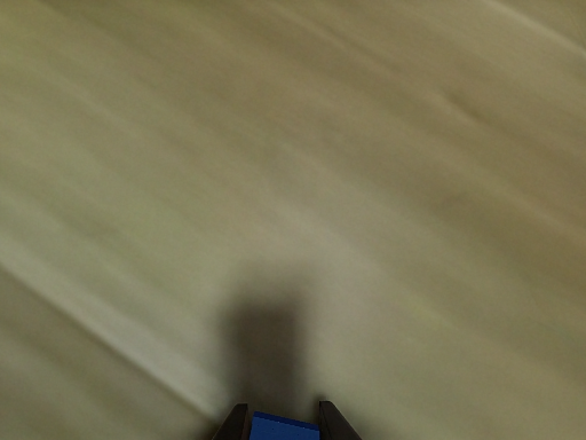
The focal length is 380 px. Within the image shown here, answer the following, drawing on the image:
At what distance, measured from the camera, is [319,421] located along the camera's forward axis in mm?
97

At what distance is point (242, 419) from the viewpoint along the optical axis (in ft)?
0.284

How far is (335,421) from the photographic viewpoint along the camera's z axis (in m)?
0.085

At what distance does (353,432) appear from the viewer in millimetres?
80

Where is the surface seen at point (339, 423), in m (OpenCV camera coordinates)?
(0.010, 0.045, 0.084)

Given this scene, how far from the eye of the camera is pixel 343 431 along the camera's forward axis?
8.0cm

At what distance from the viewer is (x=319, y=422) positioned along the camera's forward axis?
97mm

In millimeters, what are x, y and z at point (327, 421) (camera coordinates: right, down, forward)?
(8, 45, 85)

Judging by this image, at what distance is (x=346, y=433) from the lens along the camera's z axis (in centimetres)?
7.9

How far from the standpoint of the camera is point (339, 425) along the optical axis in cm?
8.3

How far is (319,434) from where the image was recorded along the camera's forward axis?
9.7 centimetres
